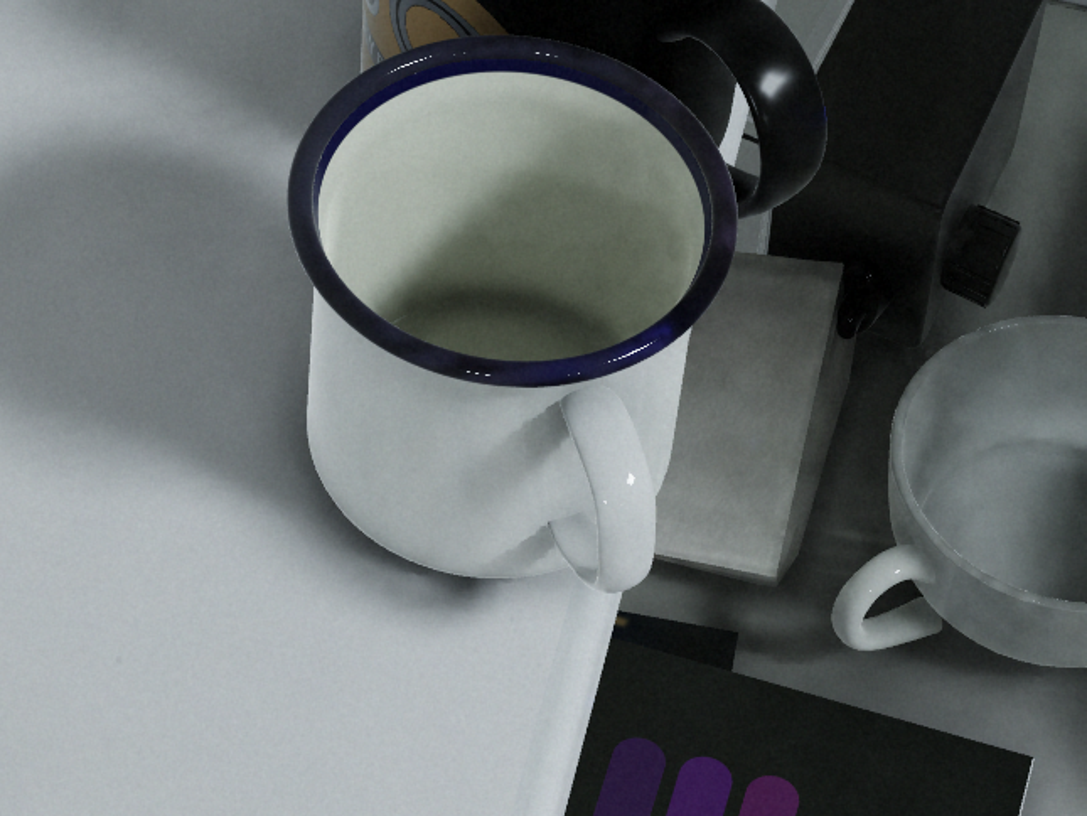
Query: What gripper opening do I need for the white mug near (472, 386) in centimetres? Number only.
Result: 8.6
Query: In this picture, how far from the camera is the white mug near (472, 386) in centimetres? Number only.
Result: 90.3
